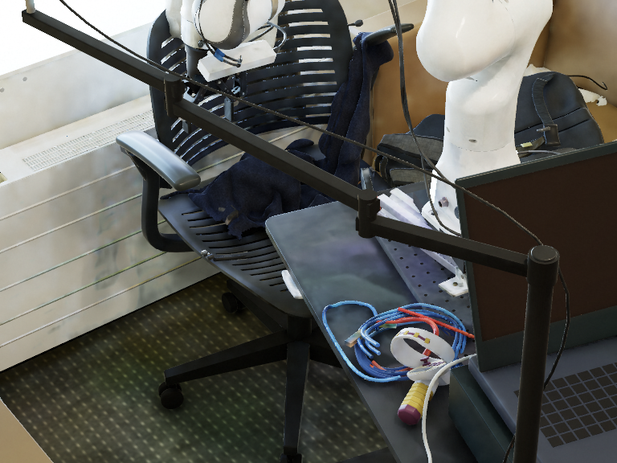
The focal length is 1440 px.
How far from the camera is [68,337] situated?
3.09 metres

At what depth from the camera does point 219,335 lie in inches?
128.44

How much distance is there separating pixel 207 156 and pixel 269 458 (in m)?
0.65

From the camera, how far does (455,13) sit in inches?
81.81

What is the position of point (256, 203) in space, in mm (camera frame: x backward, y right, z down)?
(-2906, -105, -56)

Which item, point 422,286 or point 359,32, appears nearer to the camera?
point 422,286

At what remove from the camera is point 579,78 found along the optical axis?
3311 mm

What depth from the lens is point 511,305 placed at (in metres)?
1.94

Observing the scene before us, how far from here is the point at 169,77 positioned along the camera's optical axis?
1.80m

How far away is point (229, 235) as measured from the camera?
2.90m

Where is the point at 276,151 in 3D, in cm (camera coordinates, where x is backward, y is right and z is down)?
(-171.6, -3.8, -9.5)

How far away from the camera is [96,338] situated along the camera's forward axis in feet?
10.71

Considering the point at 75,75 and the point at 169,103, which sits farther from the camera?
the point at 75,75

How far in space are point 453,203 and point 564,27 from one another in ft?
3.77

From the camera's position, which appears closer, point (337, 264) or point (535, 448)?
point (535, 448)

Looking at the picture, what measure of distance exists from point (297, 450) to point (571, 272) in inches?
41.78

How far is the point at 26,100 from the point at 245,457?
85.0 centimetres
